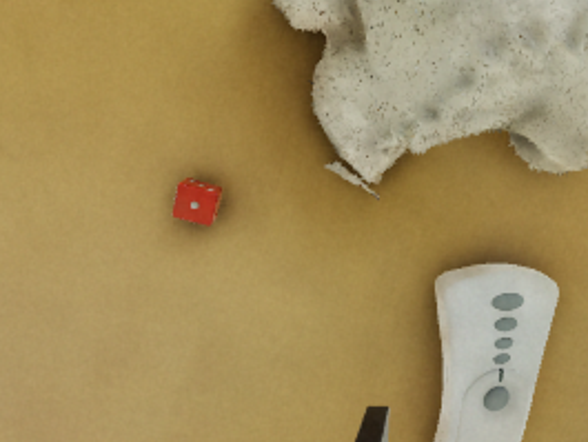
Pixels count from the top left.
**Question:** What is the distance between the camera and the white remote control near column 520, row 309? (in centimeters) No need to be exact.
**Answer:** 20 cm

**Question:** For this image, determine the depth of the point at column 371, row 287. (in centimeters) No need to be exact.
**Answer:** 23 cm

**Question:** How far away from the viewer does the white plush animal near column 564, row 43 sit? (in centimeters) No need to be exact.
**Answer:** 13 cm

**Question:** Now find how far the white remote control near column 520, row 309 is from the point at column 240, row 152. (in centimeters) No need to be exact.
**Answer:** 14 cm

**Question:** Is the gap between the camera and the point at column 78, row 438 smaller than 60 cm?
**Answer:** Yes

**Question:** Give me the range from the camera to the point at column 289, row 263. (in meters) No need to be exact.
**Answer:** 0.23 m

